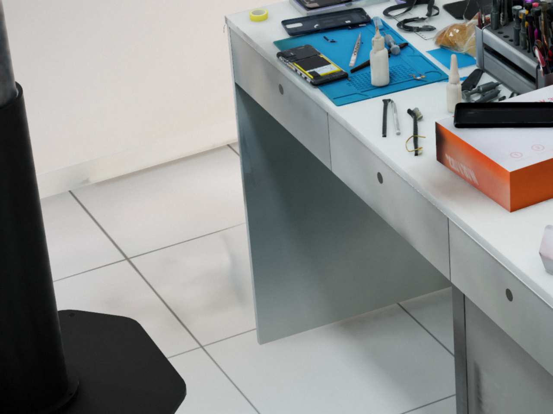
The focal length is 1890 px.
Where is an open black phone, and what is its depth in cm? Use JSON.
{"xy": [304, 59], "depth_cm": 354.5}
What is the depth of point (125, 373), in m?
3.358
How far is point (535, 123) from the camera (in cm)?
308.9
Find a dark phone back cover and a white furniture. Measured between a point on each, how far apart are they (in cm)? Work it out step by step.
Dark phone back cover: at (306, 23), depth: about 371.4 cm
White furniture: at (400, 208), depth: about 321.8 cm
Offset in the image plane: about 39.4 cm
Depth offset = 371.4 - 321.8 = 49.6 cm
Total distance = sqrt(offset in the image plane^2 + depth offset^2) = sqrt(39.4^2 + 49.6^2) = 63.3 cm
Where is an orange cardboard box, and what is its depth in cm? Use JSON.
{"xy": [519, 185], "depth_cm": 298.9}
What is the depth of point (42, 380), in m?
3.236
